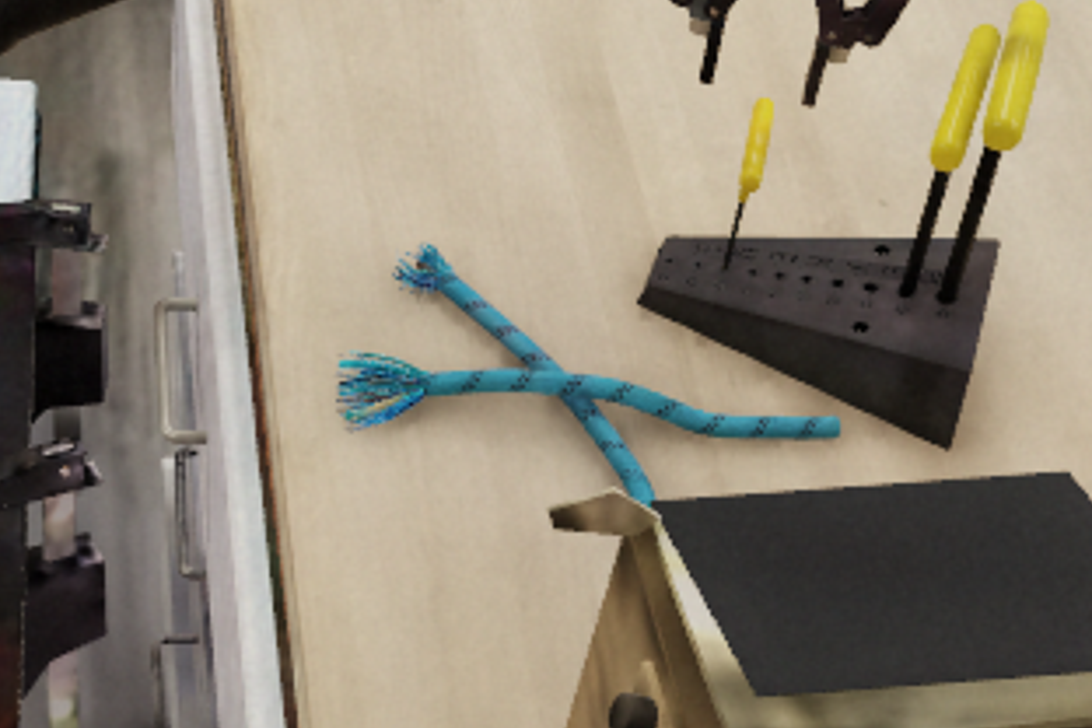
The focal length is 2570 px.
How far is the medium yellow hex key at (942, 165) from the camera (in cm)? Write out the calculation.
True size ≈ 16.1 cm
Endpoints: (899, 295), (989, 24)
Apparent size = sqrt((989 - 899)^2 + (295 - 24)^2) = 286 px
Distance = focal length * true size / apparent size = 2570 * 16.1 / 286 = 144.7 cm
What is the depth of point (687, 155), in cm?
160.0
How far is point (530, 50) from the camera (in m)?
1.654
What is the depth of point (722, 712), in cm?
78.8
